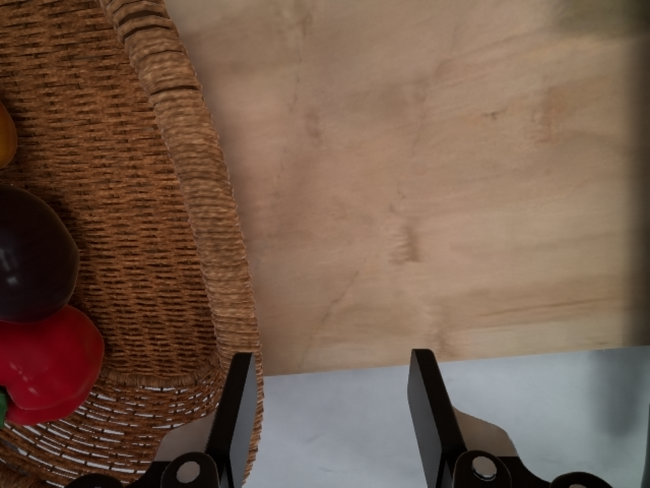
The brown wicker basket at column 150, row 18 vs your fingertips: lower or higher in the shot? Higher.
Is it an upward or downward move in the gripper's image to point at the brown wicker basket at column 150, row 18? Up.
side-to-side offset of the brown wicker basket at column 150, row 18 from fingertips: Left by 0.058 meters.
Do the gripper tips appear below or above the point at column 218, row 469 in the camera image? Above.
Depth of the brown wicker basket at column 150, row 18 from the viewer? 0.135 meters.
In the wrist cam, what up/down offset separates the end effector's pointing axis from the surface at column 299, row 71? Up by 0.083 meters.
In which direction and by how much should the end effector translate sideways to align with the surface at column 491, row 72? Right by 0.071 meters.
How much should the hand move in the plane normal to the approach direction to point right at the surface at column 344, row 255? Right by 0.009 meters, then down by 0.015 meters.
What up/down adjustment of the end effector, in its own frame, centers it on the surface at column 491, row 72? Up by 0.085 meters.
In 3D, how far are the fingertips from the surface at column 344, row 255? 0.109 meters.
